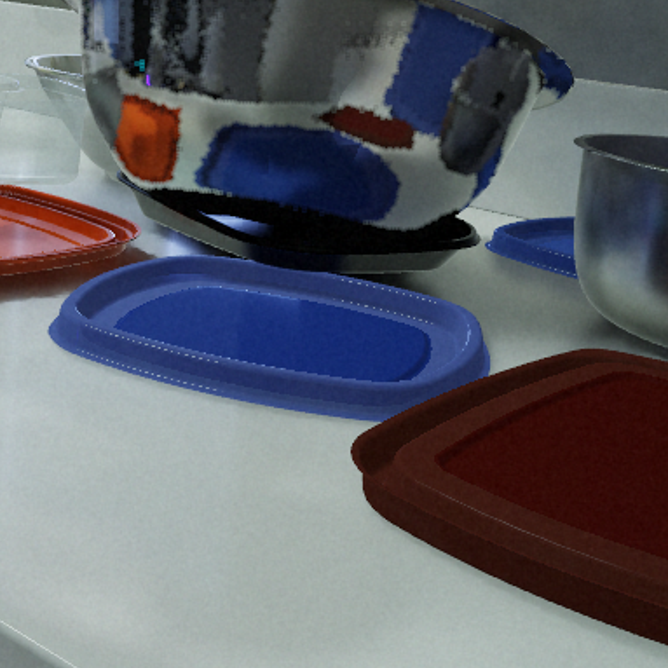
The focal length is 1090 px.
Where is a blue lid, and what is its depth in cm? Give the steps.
Position in the image: (386, 374)
Endpoints: (64, 300), (488, 371)
Span in the image = √((488 - 64)² + (371 - 300)²) = 430 px
Actual span ≈ 18.3 cm
Depth = focal length × actual span / span in the image = 1090 × 18.3 / 430 = 46.4 cm
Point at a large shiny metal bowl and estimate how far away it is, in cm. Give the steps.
Position in the image: (403, 149)
Endpoints: (80, 45), (514, 141)
Span in the image = √((514 - 80)² + (141 - 45)²) = 444 px
Actual span ≈ 22.0 cm
Depth = focal length × actual span / span in the image = 1090 × 22.0 / 444 = 54.0 cm
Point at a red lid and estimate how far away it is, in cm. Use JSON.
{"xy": [658, 539], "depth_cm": 30.4}
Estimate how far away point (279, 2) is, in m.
0.472
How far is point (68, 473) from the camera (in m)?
0.339
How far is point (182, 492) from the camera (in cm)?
33.4
